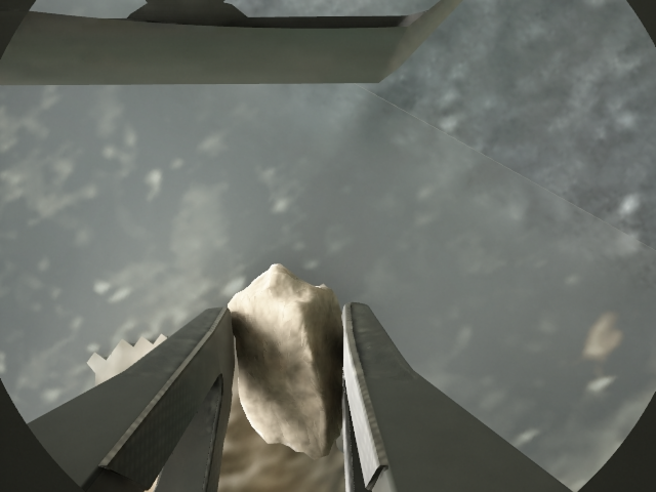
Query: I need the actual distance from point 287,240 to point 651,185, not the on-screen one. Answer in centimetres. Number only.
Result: 10.2
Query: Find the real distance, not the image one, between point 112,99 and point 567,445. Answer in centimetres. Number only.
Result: 16.3
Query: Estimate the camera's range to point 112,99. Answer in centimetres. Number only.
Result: 15.1
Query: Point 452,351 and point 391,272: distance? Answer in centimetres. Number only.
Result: 2.9
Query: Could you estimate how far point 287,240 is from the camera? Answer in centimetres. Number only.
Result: 15.3
